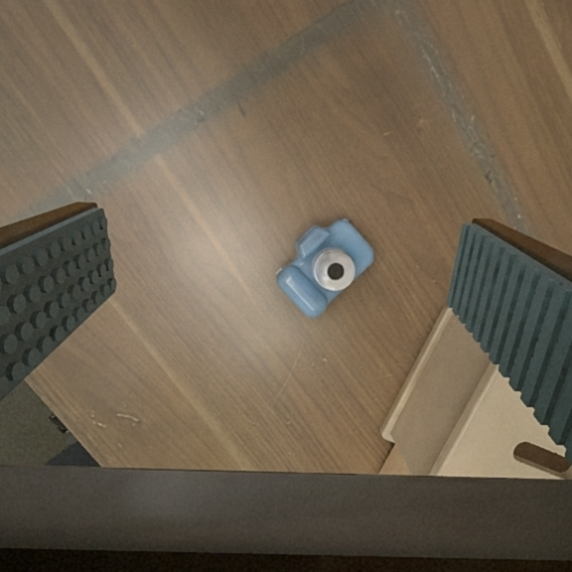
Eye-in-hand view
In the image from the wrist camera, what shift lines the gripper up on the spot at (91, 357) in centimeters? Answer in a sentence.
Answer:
I'd say 18.8 centimetres left and 17.3 centimetres down.
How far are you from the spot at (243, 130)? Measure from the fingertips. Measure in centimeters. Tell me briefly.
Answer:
roughly 26.2 centimetres
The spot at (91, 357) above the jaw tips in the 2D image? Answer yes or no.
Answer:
No.
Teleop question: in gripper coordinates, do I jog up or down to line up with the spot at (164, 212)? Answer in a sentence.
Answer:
The gripper should go down.
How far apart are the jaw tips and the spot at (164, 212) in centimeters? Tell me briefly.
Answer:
26.8 centimetres from the fingertips.
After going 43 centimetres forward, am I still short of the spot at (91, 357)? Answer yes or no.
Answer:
No
